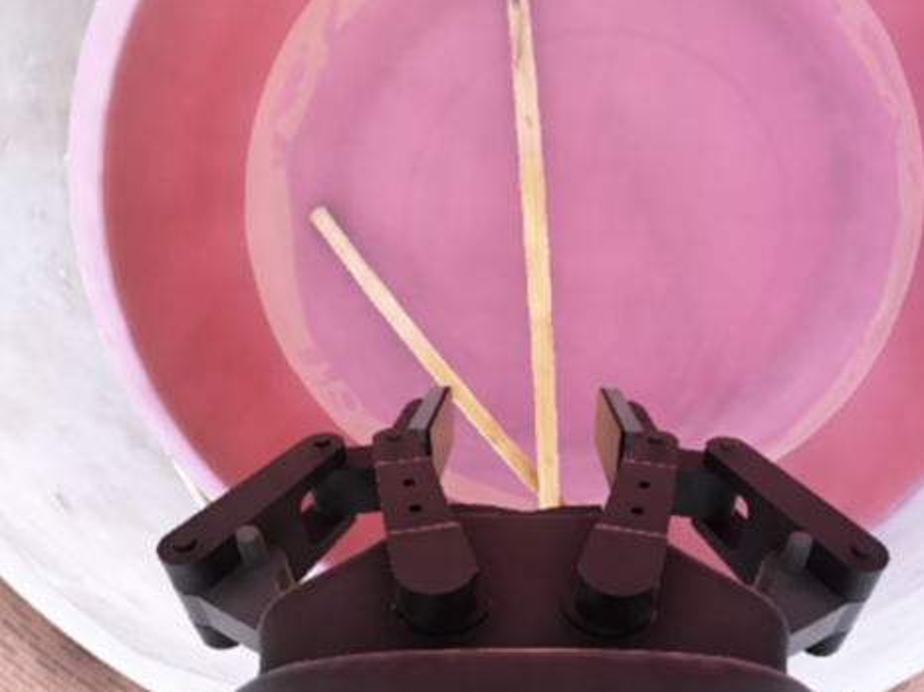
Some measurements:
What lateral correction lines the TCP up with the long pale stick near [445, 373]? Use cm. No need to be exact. Left by 4 centimeters
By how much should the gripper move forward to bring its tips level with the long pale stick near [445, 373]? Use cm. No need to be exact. 9 centimeters
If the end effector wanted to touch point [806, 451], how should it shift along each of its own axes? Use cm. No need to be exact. Right by 20 centimeters / down by 8 centimeters / forward by 11 centimeters
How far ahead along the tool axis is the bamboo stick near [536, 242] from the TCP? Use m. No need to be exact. 0.06 meters
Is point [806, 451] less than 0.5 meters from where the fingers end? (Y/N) Y
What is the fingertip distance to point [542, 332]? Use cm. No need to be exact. 6 centimeters
